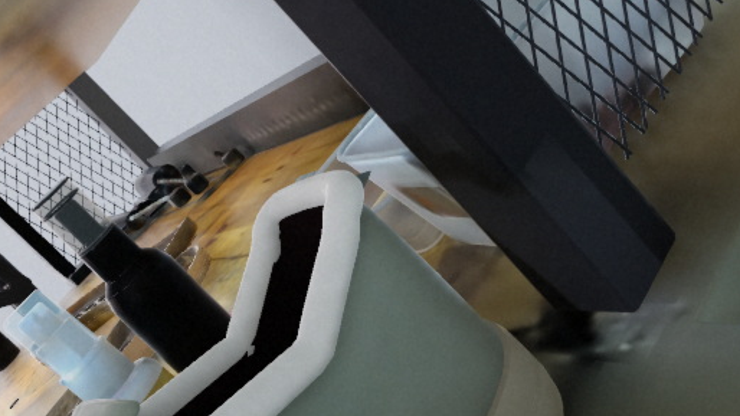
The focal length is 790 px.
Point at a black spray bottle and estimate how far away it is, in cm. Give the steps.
Pixel: (157, 297)
Edge pixels: (125, 325), (182, 267)
Apparent span = √((182 − 125)² + (325 − 267)²) = 81 px
Physical span ≈ 3.7 cm
Distance = focal length × physical span ÷ apparent span = 790 × 3.7 ÷ 81 = 36.1 cm
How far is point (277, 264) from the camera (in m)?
0.268
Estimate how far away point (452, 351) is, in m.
0.229
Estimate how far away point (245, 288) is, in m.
0.262
